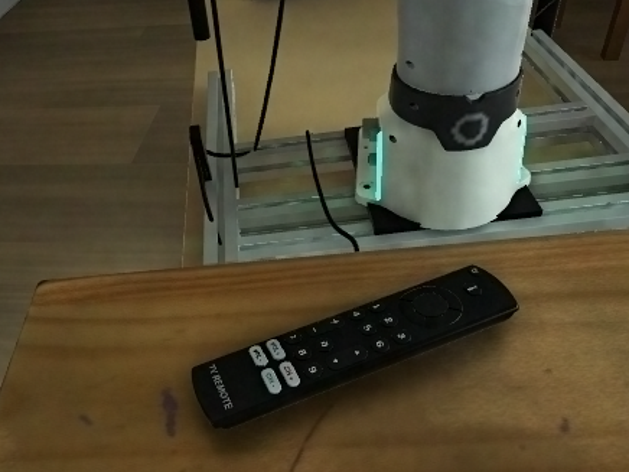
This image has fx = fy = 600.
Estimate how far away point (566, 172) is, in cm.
65.8
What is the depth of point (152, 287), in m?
0.340
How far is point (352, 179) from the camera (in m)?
0.758
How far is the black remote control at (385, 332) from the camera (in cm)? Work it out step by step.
Actual size ≈ 15.7 cm
Edges: (197, 402), (507, 288)
Size in the image = sqrt((507 - 197)^2 + (402 - 288)^2) = 330 px
Depth = focal length * actual size / size in the image = 600 * 15.7 / 330 = 28.5 cm
